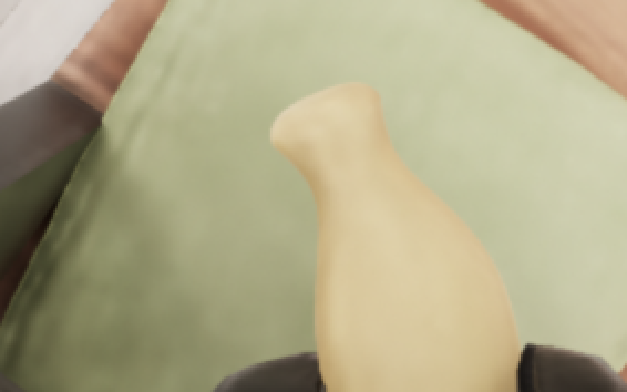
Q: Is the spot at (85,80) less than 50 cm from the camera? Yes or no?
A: yes
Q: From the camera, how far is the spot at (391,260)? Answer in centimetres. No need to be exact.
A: 17 cm
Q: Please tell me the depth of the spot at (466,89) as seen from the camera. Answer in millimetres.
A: 227 mm
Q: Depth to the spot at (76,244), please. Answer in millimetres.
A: 241 mm
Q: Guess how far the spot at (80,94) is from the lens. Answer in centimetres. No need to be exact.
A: 24 cm
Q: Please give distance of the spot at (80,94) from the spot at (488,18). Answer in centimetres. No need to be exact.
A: 8 cm
